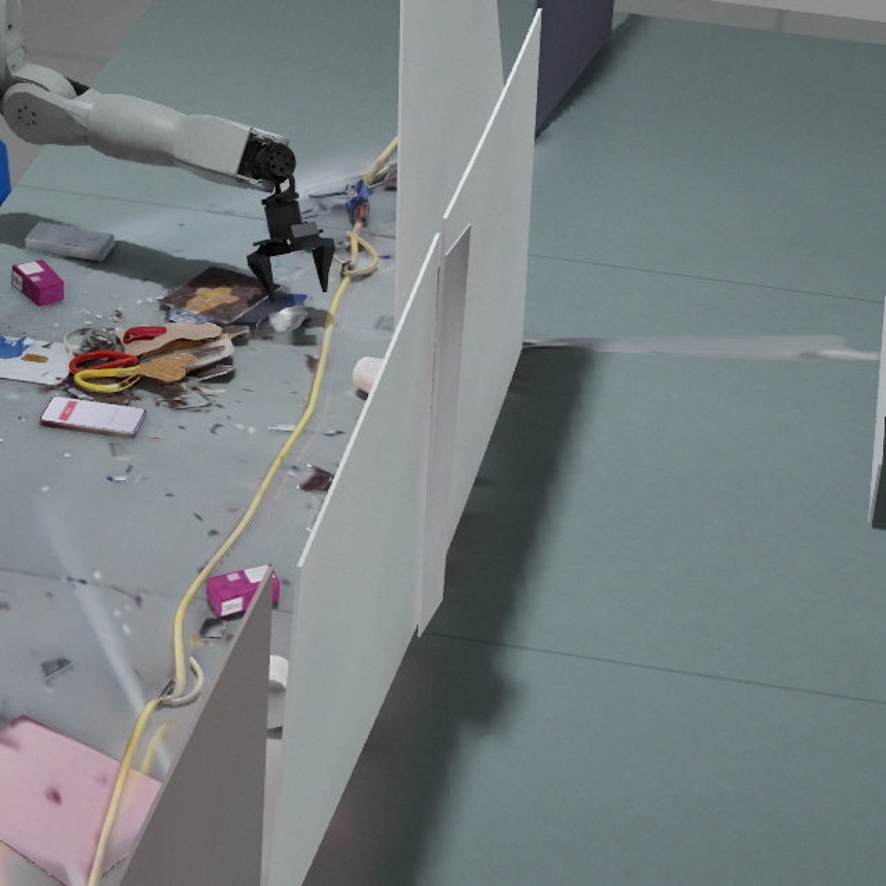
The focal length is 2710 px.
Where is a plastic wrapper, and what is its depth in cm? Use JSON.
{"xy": [284, 324], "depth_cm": 442.6}
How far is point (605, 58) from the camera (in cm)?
555.5
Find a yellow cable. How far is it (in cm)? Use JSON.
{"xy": [310, 407], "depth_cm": 424.1}
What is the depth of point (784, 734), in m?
3.598
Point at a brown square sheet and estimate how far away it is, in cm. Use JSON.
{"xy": [201, 296], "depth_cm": 450.2}
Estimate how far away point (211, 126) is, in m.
4.398
